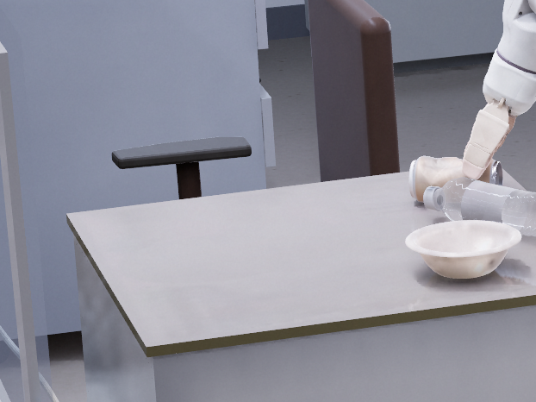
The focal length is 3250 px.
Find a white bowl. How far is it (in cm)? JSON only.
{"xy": [483, 248], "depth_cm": 424.8}
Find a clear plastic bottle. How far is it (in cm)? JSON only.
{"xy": [503, 208], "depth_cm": 432.1}
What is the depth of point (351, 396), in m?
4.084
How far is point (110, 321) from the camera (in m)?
4.305
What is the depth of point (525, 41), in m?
4.383
